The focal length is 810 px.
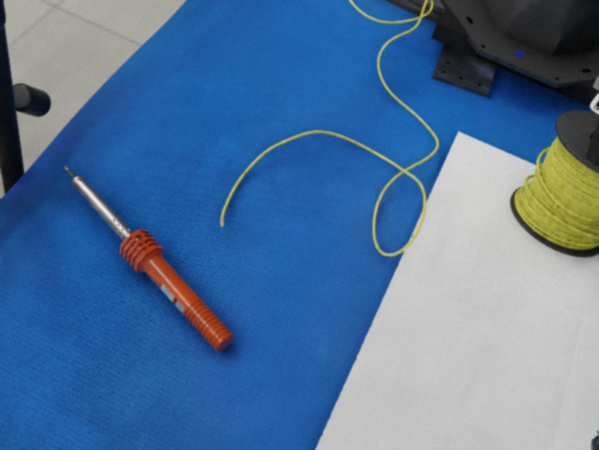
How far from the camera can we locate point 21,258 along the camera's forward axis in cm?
61.2

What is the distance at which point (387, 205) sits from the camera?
0.712 m

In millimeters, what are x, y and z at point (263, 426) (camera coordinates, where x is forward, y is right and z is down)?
(565, -25, 140)

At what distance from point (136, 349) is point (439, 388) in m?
0.221

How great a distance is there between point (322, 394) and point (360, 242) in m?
0.147

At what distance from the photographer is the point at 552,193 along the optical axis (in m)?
0.668

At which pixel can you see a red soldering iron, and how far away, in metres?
(216, 335), 0.584 metres

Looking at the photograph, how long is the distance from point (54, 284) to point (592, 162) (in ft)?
1.343

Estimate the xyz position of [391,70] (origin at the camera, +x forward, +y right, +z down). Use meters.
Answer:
(0.826, 0.094, -0.157)

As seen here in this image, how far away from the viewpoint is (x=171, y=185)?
682 mm

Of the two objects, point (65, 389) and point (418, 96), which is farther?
point (418, 96)

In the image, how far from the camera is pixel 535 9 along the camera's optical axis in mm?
798

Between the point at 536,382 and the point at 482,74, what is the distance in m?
0.358

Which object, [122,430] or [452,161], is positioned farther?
[452,161]

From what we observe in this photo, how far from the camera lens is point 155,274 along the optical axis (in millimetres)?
605

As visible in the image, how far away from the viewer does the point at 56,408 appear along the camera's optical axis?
0.546 m

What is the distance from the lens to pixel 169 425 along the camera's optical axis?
55.3 cm
